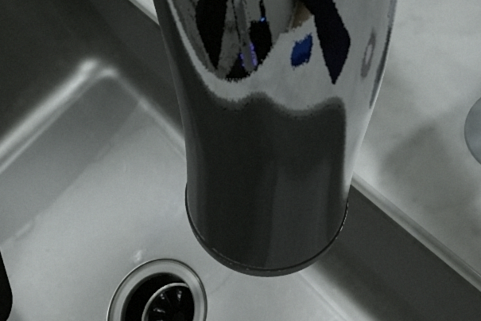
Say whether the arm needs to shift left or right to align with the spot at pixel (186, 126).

left

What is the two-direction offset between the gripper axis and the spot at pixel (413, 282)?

right: 90 mm, down: 152 mm

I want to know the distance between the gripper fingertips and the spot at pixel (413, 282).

about 258 mm

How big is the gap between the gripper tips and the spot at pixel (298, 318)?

about 397 mm

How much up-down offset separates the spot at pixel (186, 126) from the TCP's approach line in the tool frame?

up: 18 mm

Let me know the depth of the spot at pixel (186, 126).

about 91 mm

